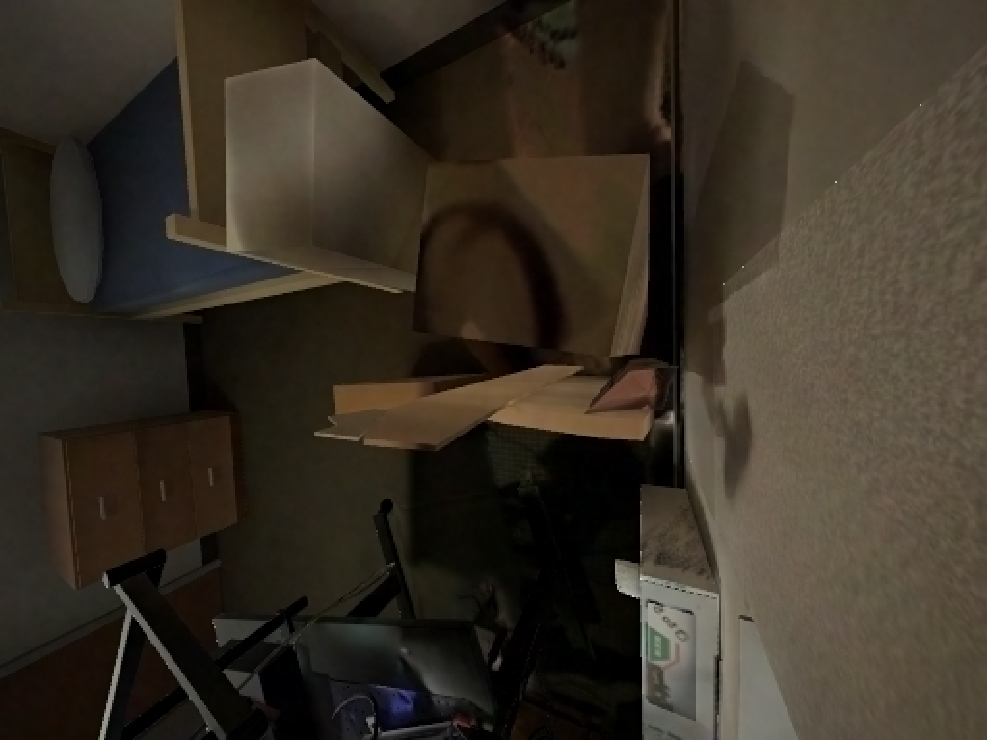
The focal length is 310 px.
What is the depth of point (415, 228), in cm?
77.4
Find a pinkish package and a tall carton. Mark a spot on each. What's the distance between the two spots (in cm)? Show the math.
Pinkish package: pixel (635, 384), depth ≈ 43.9 cm
Tall carton: pixel (546, 288), depth ≈ 23.6 cm
Offset in the image plane ≈ 18.2 cm
Depth offset = 43.9 − 23.6 = 20.3 cm
Total distance = √(offset in the image plane² + depth offset²) = √(18.2² + 20.3²) = 27.3 cm
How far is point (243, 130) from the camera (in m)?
0.560
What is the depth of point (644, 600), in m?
0.579
